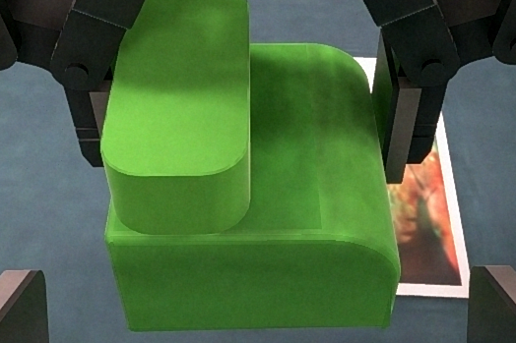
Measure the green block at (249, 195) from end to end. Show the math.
Actual span ~ 7.6 cm
Edges: (248, 4), (251, 329)
Apparent span = sqrt((251 - 248)**2 + (329 - 4)**2) = 325 px
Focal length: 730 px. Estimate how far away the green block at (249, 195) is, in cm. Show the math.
Depth = focal length * actual span / apparent span = 730 * 7.6 / 325 = 17.1 cm
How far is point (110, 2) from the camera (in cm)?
14.1
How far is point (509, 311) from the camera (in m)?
0.12
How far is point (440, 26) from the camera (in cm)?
15.1
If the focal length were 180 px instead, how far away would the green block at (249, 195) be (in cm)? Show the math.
Depth = focal length * actual span / apparent span = 180 * 7.6 / 325 = 4.2 cm
